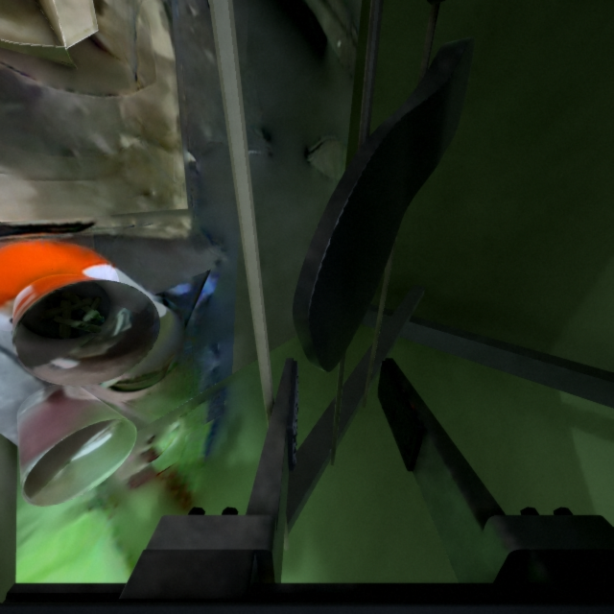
- farther target (the spot at pixel column 459, row 539, the cup at pixel column 60, row 434): the cup at pixel column 60, row 434
- farther from camera (the spot at pixel column 518, row 163 vs the spot at pixel column 106, row 464): the spot at pixel column 518, row 163
- excess range of the spot at pixel column 369, row 266 relative to the spot at pixel column 342, row 195: 0.045 metres
- depth reading for the spot at pixel column 536, row 177: 0.518 metres
